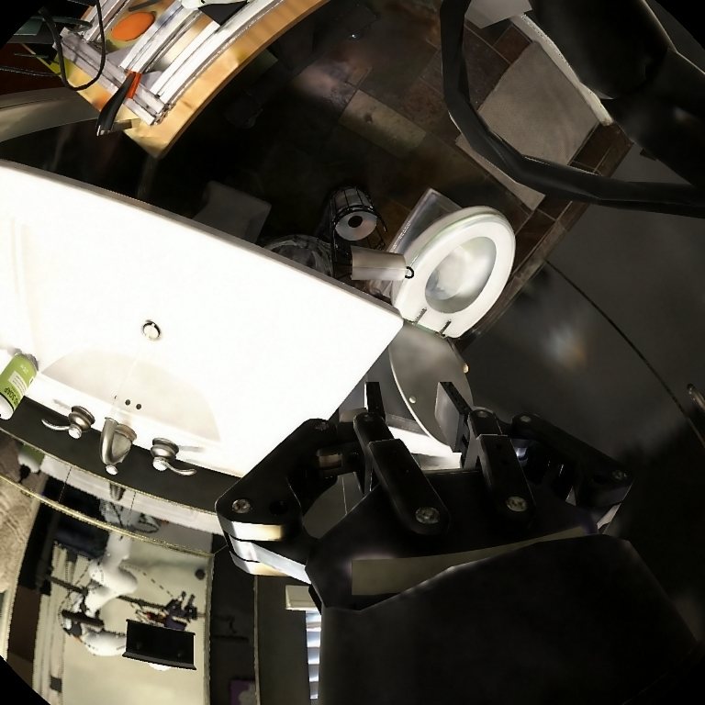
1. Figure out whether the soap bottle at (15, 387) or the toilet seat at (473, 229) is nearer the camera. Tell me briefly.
That would be the soap bottle.
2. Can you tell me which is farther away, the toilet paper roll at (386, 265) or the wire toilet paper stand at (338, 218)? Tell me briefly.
The more distant is the wire toilet paper stand.
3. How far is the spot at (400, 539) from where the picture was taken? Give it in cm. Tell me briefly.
It's roughly 6.8 centimeters from the lens.
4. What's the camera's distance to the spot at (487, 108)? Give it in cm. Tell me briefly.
It's about 88.4 centimeters away.
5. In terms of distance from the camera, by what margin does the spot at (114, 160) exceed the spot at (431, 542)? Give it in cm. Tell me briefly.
The gap is 57.2 centimeters.
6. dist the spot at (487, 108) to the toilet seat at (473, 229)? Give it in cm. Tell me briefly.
~57.5 centimeters
